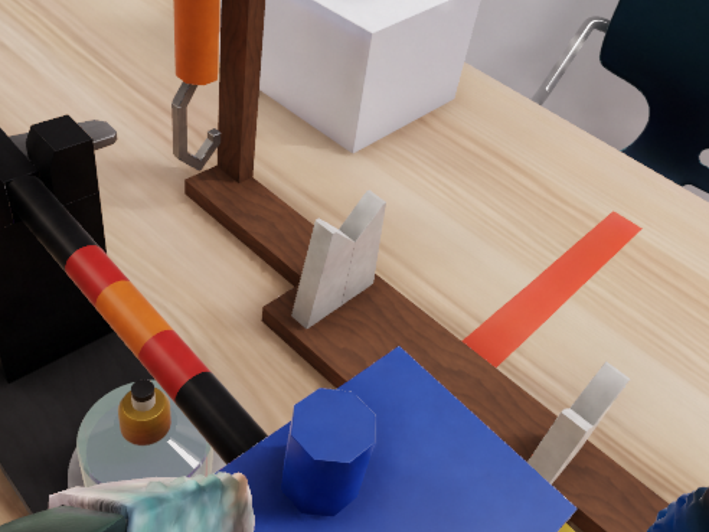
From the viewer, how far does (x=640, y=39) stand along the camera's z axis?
822mm

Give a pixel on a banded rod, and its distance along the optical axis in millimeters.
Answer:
[84, 258], 203 millimeters

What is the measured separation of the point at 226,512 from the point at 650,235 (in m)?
0.393

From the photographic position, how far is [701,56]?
0.816 m

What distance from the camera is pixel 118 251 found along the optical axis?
0.337 meters

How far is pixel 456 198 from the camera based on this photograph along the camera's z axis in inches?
16.00

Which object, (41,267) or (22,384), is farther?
(22,384)

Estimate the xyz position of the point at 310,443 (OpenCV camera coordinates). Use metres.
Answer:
(-0.008, 0.033, 0.132)

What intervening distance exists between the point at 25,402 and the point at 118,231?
0.351 feet

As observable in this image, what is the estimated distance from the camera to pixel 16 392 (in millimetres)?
265

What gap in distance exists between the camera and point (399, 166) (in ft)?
1.376

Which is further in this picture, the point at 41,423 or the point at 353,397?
the point at 41,423

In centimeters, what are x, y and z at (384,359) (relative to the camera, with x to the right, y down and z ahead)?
(0.7, 2.3, 17.6)

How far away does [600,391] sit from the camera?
247mm

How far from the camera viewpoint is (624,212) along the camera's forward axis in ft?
1.387

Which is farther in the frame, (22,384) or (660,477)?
(660,477)

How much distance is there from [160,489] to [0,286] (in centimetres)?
20.1

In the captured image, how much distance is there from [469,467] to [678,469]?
18.5 centimetres
